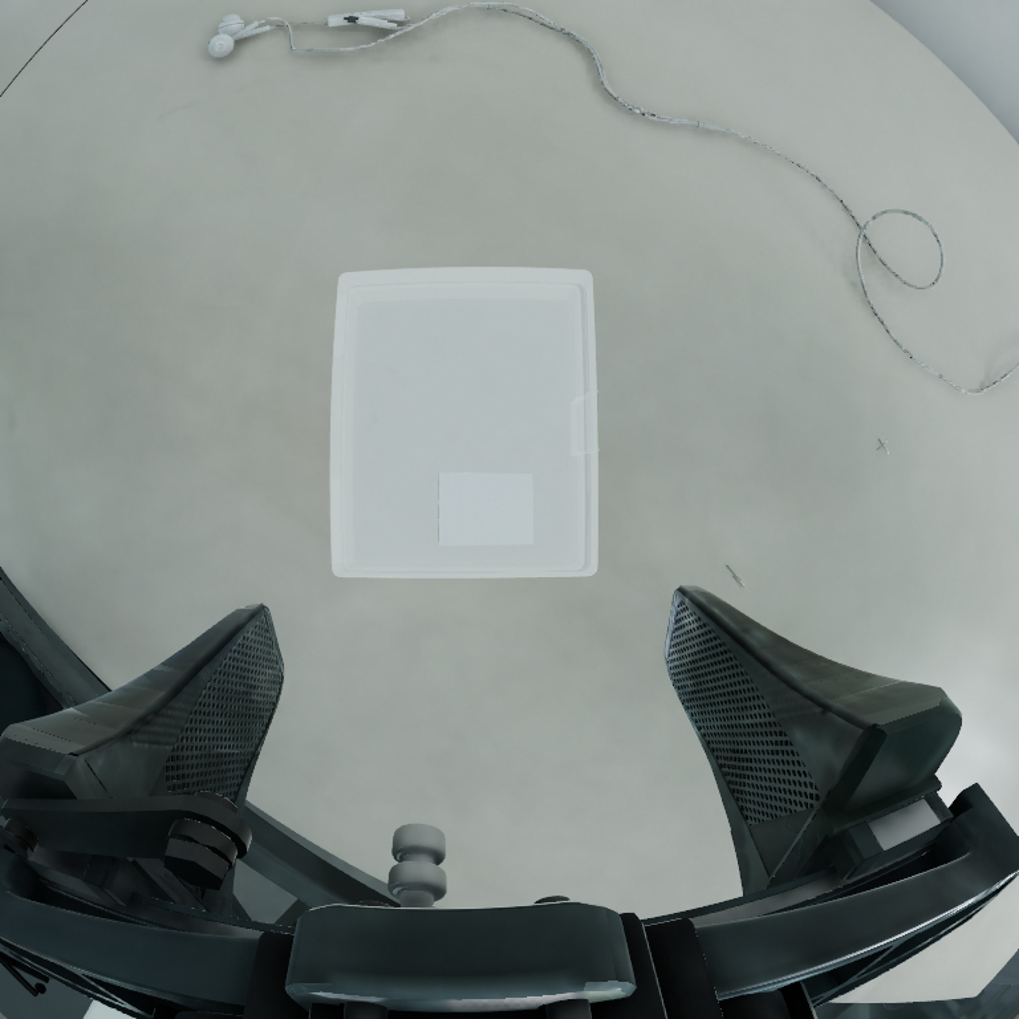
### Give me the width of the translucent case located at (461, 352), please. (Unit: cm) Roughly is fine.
Roughly 9 centimeters

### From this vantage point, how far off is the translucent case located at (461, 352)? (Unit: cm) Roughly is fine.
Roughly 17 centimeters

